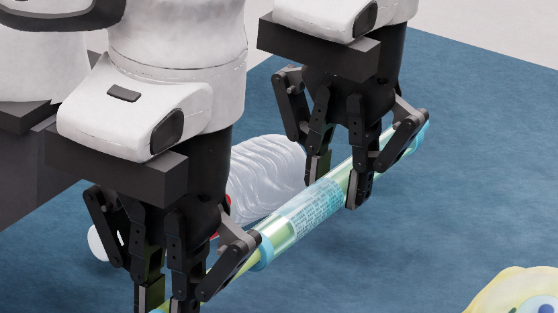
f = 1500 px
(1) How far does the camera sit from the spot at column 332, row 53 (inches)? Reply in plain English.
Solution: The range from the camera to the spot at column 332, row 53 is 43.0 in.
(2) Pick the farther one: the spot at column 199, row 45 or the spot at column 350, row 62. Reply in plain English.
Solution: Between the spot at column 199, row 45 and the spot at column 350, row 62, the one lying at greater depth is the spot at column 350, row 62.
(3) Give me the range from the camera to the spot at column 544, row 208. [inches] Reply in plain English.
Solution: The depth of the spot at column 544, row 208 is 54.9 in.
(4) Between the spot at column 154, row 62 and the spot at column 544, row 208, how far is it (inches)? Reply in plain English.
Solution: Going straight from the spot at column 544, row 208 to the spot at column 154, row 62 covers 23.5 in.
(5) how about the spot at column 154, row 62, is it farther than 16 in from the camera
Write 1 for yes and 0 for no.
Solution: 1
